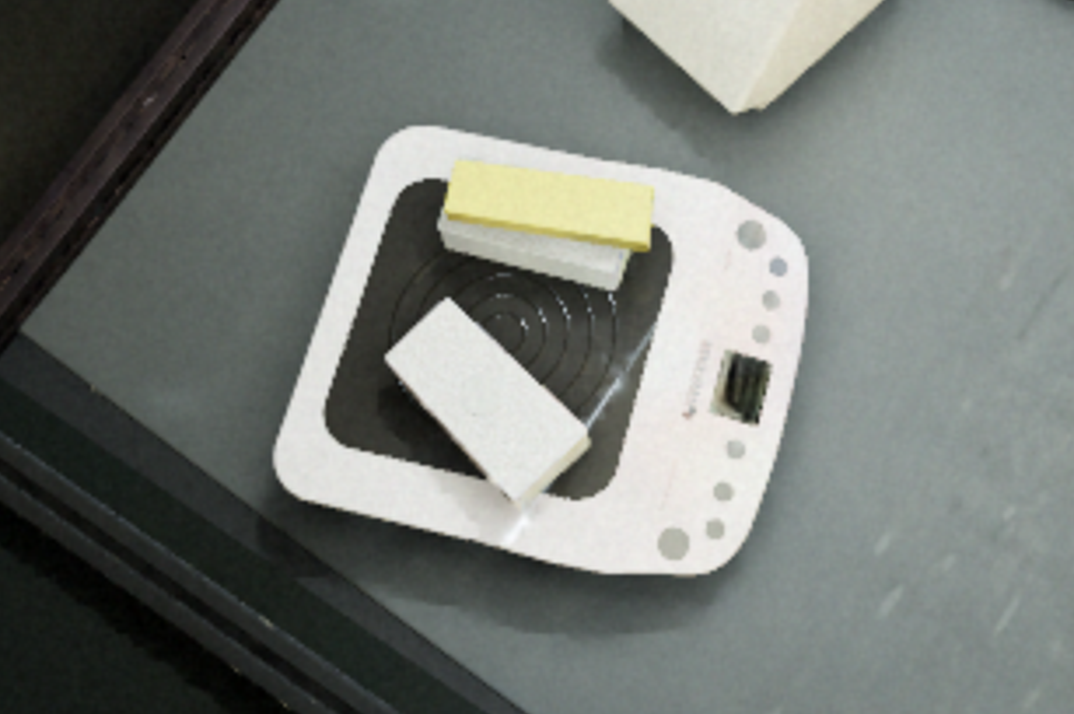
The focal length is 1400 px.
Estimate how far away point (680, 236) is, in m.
0.54
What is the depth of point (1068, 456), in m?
0.54
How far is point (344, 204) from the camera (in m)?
0.59
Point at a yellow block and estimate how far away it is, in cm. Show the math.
Position in the image: (592, 215)
Endpoints: (448, 191), (650, 218)
Span in pixels = √((650 - 448)² + (218 - 191)²) = 204 px
Actual span ≈ 7.5 cm
Distance from the camera = focal length · actual span / span in pixels = 1400 · 7.5 / 204 = 51.5 cm
